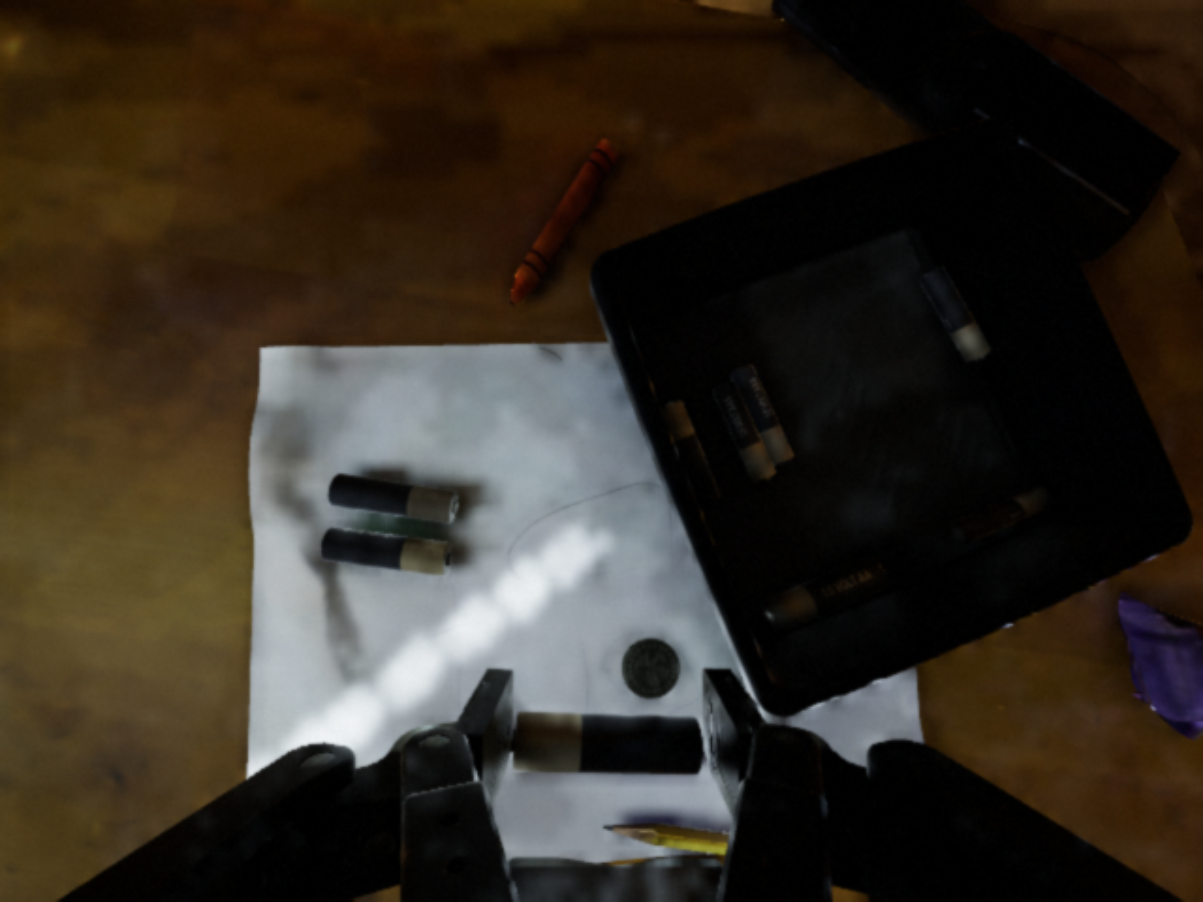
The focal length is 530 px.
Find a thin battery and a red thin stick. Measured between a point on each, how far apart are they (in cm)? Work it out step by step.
Thin battery: pixel (937, 282), depth ≈ 23.0 cm
Red thin stick: pixel (546, 245), depth ≈ 23.3 cm
Offset in the image plane ≈ 17.1 cm
Depth offset = 23.3 − 23.0 = 0.3 cm
Straight-line distance = √(offset in the image plane² + depth offset²) = √(17.1² + 0.3²) = 17.1 cm
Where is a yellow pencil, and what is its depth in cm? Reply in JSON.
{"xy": [668, 835], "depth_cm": 21.2}
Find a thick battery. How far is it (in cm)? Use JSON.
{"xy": [540, 739], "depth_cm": 13.3}
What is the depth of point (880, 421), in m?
0.23
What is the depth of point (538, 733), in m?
0.13
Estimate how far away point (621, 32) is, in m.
0.25
